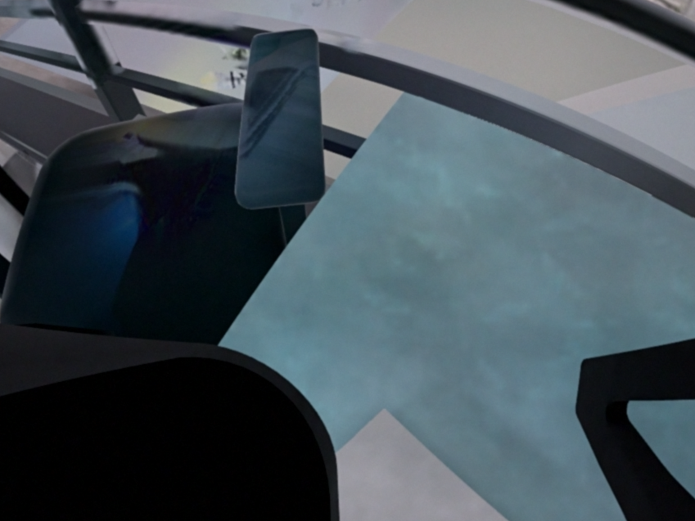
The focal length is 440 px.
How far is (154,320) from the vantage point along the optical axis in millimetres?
531

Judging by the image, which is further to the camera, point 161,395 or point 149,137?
point 149,137

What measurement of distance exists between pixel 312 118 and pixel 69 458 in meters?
0.41

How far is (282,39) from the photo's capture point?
455 mm

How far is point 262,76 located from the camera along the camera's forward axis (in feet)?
1.40

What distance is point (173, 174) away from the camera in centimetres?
64.0

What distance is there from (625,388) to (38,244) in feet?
2.54

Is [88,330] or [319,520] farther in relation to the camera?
[88,330]

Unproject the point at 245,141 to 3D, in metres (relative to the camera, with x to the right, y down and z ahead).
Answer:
(-0.095, -0.110, 0.388)

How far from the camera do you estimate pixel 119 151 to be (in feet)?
2.23

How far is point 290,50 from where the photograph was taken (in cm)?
44.6

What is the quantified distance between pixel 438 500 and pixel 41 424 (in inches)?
5.58

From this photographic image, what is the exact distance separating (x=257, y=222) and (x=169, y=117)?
1.020 feet

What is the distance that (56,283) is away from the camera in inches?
22.04

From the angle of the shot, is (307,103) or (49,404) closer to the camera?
(49,404)

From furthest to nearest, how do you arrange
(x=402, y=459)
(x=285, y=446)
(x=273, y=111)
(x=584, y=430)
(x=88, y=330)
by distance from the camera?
1. (x=273, y=111)
2. (x=88, y=330)
3. (x=402, y=459)
4. (x=584, y=430)
5. (x=285, y=446)

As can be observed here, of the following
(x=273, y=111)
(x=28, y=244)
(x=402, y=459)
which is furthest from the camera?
(x=28, y=244)

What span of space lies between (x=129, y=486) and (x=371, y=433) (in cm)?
13.5

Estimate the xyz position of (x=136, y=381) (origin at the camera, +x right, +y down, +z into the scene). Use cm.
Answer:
(-1.0, 0.6, 1.9)

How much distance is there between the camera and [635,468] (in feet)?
0.21

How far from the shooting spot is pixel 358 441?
0.470 feet

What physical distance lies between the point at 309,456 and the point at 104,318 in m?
0.62

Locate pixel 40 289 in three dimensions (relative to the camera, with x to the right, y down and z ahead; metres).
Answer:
(-0.472, 0.046, 0.556)
